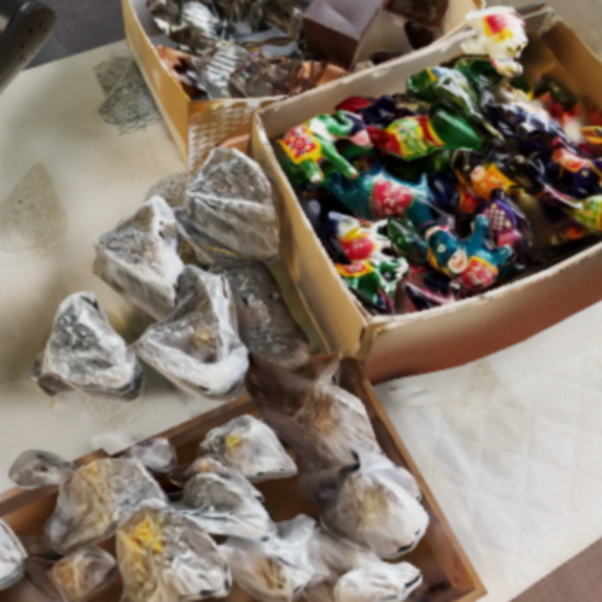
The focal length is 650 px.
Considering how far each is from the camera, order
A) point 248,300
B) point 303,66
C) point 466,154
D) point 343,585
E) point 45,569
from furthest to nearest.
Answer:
1. point 303,66
2. point 466,154
3. point 248,300
4. point 45,569
5. point 343,585

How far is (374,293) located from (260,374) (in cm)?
12.5

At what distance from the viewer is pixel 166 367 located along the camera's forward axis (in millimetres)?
520

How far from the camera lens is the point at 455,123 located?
646 mm

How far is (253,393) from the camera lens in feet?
1.806

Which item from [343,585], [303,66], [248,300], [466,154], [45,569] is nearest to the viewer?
[343,585]

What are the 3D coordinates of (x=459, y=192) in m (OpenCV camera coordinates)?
(0.163, -0.112, 0.668)

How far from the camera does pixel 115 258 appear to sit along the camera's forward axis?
1.770 feet

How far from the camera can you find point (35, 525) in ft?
1.923

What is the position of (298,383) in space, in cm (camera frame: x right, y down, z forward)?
(-0.3, 7.2, 58.5)

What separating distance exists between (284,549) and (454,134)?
1.369 feet

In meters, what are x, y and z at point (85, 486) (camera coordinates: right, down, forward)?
(-0.171, 0.146, 0.519)

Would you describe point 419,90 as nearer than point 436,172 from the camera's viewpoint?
Yes

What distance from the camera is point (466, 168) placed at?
0.650 m

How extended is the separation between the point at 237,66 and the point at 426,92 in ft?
0.761

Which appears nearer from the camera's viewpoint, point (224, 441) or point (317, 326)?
point (224, 441)

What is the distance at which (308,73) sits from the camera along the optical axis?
2.430ft

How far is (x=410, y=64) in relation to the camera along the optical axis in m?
0.675

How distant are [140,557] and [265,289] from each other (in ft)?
0.824

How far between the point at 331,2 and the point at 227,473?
53.2cm

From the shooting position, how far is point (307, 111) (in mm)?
656

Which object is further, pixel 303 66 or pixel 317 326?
pixel 303 66

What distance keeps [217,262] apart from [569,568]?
106.5 cm
